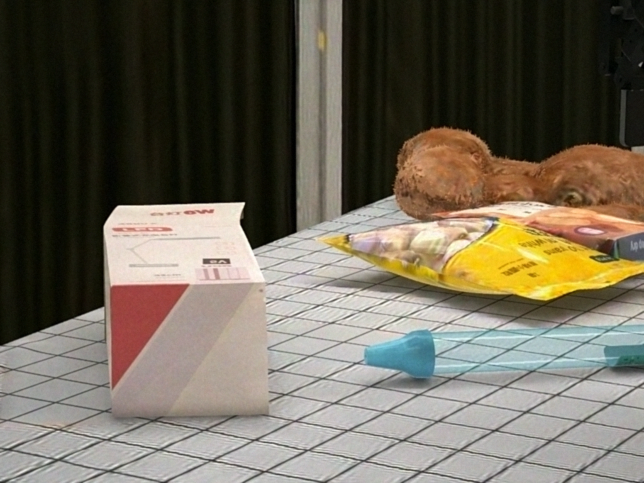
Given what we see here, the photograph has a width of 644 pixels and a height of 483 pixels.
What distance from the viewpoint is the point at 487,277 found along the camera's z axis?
1418mm

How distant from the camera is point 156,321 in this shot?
3.671ft

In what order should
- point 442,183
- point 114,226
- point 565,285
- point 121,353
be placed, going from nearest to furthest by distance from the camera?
point 121,353 → point 114,226 → point 565,285 → point 442,183

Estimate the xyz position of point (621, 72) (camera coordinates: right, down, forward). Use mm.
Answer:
(197, -112, 1182)

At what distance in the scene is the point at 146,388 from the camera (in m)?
1.127

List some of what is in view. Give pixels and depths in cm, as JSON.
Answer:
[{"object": "white light bulb box", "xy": [168, 260], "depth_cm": 118.8}]

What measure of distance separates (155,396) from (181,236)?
0.570 feet

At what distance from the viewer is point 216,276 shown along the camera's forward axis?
3.742ft

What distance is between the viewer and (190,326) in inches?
44.18

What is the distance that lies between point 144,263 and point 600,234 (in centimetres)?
50.9

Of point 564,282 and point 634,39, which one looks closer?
point 634,39

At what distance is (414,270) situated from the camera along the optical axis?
148.2 centimetres

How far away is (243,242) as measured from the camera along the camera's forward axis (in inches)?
49.30

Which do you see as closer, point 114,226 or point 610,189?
point 114,226

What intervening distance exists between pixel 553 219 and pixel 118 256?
1.707ft

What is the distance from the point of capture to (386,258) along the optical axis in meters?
1.494

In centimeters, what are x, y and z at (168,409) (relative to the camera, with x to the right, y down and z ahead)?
(-9.6, 10.5, 113.0)

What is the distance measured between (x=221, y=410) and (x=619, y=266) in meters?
0.485
